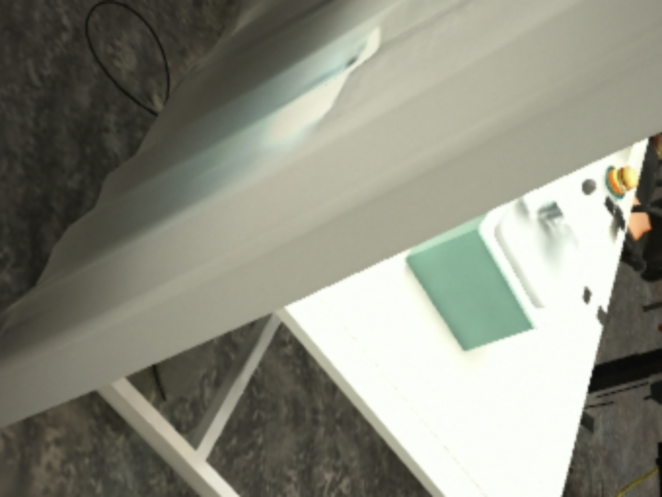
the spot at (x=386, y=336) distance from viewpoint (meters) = 2.25
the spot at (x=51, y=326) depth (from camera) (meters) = 2.19
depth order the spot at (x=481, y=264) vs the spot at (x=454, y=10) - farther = spot at (x=481, y=264)
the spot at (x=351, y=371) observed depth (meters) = 2.14
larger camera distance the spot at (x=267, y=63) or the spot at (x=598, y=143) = spot at (x=267, y=63)
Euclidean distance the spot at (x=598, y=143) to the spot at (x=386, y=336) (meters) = 1.03
